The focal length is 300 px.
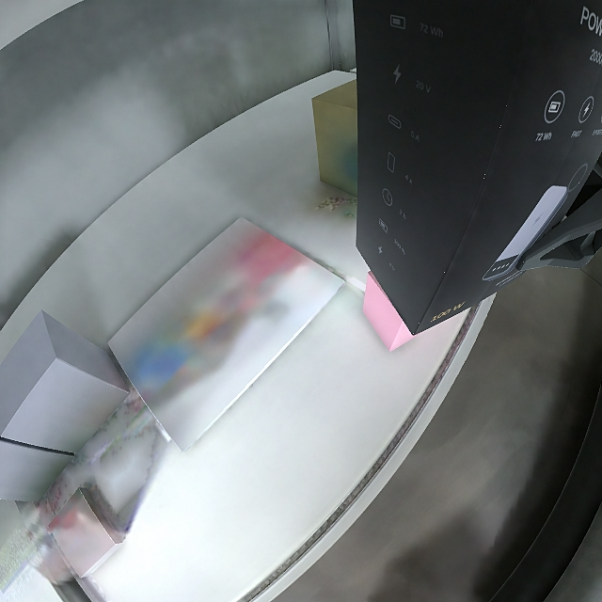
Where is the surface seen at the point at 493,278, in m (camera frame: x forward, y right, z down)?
(0.136, 0.104, -0.012)

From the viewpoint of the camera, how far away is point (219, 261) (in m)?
0.277

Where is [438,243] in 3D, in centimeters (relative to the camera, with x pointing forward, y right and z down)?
(10.0, 5.1, -2.1)

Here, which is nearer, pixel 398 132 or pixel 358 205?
pixel 398 132

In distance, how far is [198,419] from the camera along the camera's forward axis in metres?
0.204

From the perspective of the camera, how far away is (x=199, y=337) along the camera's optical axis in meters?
0.239

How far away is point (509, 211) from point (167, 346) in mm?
255

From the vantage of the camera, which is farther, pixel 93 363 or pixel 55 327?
pixel 93 363

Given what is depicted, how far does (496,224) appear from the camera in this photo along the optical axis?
8.7 cm

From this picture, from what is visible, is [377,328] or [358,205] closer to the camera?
[358,205]

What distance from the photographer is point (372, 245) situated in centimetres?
16.4

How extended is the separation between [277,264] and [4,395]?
0.265m

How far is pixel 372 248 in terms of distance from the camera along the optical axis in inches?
6.46

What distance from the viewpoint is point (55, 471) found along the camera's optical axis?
17.8 cm

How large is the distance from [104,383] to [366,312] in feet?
0.716

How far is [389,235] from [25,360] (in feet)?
0.845

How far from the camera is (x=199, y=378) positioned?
8.67 inches
